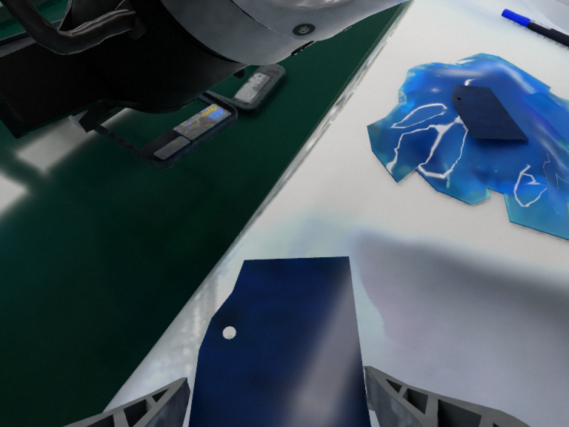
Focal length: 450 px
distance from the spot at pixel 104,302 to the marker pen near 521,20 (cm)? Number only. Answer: 51.9
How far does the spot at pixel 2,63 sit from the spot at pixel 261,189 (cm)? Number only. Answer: 18.4
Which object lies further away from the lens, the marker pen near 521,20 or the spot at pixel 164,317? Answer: marker pen near 521,20
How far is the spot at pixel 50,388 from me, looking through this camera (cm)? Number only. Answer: 21.9
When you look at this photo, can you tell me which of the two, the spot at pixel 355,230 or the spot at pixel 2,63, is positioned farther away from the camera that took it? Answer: spot at pixel 355,230
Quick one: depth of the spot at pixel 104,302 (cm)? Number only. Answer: 25.2
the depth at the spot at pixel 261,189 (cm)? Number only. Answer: 32.3
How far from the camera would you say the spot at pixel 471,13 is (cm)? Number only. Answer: 51.3
